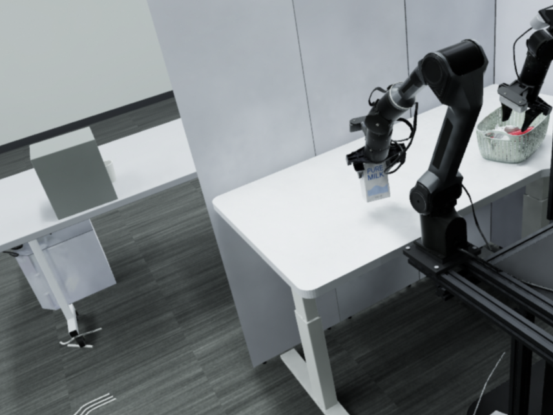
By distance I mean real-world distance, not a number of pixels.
Q: How long would a straight line from the spot at pixel (513,223) to the spot at pixel (393,326) be? Use a full sentence.
A: Going straight from the spot at pixel (513,223) to the spot at pixel (393,326) covers 2.3 ft.
Q: How long would a straight line from the spot at pixel (314,64) to the spot at pixel (218,378) be? Use a full sentence.
A: Going straight from the spot at pixel (314,64) to the spot at pixel (218,378) covers 3.9 ft.
Q: How long would a straight line from the spot at pixel (97,162) to the spot at pixel (20,383) be? Use a full sentence.
A: Going straight from the spot at pixel (97,162) to the spot at pixel (20,383) covers 3.7 ft.
Q: Camera distance of the spot at pixel (97,162)? Use a full sentence.
A: In this image, the depth of the spot at pixel (97,162) is roughly 5.6 ft.
